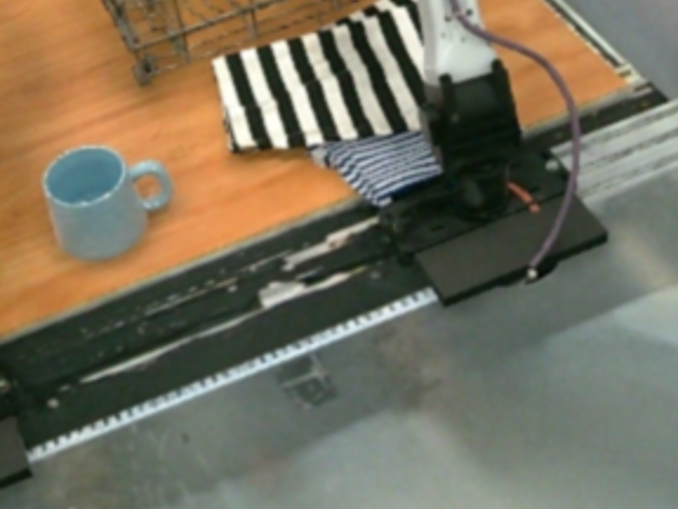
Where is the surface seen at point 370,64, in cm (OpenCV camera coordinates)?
(3.6, -22.3, 135.2)

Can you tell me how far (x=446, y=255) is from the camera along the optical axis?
1164 mm

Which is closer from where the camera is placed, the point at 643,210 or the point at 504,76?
the point at 504,76

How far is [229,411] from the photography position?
3.541ft

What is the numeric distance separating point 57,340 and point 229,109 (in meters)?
0.342

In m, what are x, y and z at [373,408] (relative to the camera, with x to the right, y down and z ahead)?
(0.031, 0.143, 1.070)

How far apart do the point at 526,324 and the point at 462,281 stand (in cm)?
7.3

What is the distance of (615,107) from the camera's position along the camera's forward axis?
1.326 m

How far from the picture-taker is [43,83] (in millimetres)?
1421

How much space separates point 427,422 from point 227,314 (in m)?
0.236

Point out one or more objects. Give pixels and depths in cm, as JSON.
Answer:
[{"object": "light blue cup", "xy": [100, 215], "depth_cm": 116.7}]

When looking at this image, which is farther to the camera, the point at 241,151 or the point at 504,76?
the point at 241,151

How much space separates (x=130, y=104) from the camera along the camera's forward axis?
1379 mm

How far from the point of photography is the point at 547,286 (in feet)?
3.769

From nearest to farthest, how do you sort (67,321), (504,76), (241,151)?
(504,76)
(67,321)
(241,151)

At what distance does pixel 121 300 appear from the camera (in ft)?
3.929

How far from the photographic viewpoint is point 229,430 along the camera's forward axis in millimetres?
1066

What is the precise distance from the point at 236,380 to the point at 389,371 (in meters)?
0.147
